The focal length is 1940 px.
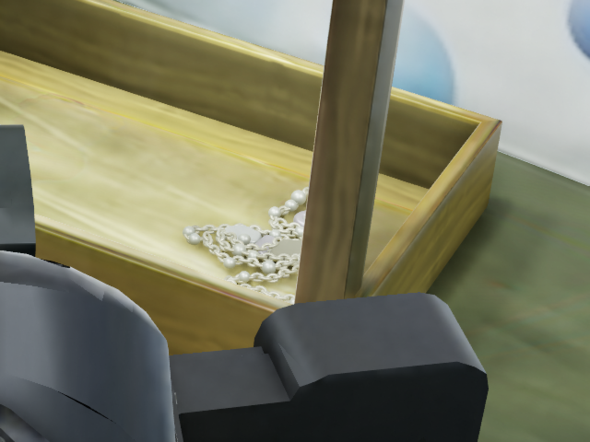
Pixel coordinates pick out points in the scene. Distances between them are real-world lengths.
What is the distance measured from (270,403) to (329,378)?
0.014 metres

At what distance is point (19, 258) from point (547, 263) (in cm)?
45.8

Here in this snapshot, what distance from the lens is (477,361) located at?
1.423 feet

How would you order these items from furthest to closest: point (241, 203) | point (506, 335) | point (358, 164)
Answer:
point (241, 203) → point (506, 335) → point (358, 164)

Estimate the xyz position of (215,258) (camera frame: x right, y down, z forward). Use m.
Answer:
(-0.028, 0.013, 0.690)

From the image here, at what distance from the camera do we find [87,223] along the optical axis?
70.0 centimetres

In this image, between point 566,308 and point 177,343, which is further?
point 566,308

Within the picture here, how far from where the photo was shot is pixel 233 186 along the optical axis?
72.9 cm

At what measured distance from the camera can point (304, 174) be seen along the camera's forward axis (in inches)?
29.16

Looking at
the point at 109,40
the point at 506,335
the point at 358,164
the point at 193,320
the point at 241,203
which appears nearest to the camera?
the point at 358,164

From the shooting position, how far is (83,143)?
74.4 centimetres

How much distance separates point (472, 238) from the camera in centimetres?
72.3

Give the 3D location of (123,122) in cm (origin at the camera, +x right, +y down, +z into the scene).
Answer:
(-6.7, -3.8, 75.9)

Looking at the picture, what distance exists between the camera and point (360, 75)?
0.565 m

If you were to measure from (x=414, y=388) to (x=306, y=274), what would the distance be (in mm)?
186

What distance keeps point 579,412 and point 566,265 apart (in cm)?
8.5

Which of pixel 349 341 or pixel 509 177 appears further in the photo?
pixel 509 177

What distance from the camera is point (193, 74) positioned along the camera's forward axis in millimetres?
760

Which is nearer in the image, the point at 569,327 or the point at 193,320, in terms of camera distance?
the point at 193,320

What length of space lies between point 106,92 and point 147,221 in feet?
0.299

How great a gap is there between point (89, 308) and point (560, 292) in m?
0.442

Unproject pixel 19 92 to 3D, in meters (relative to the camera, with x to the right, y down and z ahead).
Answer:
(-0.109, -0.051, 0.770)

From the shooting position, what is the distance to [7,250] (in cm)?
43.2
